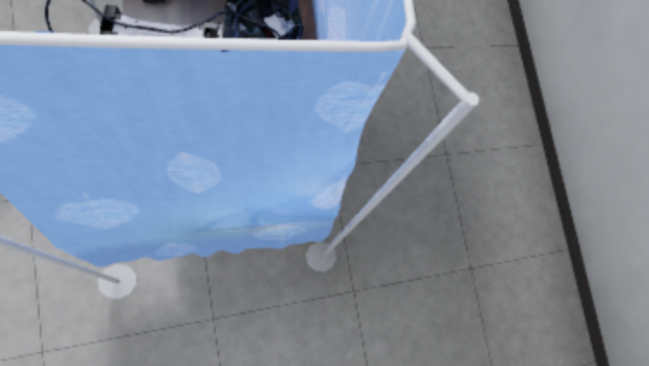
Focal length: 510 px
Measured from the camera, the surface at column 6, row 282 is 223 cm away.
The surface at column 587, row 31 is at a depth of 224 cm.
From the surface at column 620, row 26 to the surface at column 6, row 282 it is 267 cm.
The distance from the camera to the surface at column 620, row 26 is 203 cm.
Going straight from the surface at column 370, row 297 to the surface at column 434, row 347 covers 39 cm.
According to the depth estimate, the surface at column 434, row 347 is 232 cm from the camera.
